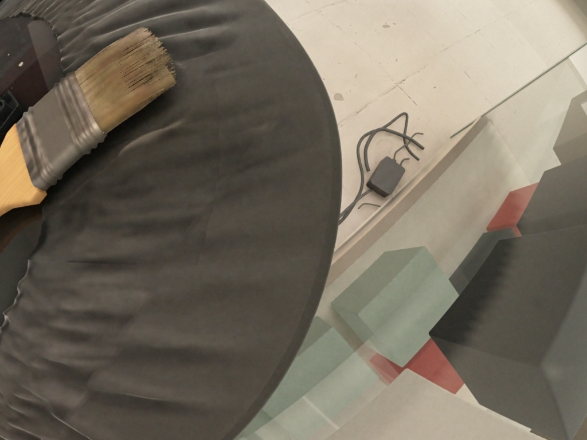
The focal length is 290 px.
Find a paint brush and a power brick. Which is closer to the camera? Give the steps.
Paint brush: at (69, 123), depth ≈ 7.4 cm
Power brick: at (387, 169), depth ≈ 56.8 cm
Compare the depths: 7.4 < 56.8
Closer to the camera: paint brush
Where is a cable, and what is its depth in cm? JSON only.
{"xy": [374, 132], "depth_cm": 59.5}
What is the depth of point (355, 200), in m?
0.565
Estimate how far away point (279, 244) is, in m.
0.094
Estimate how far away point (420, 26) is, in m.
0.709
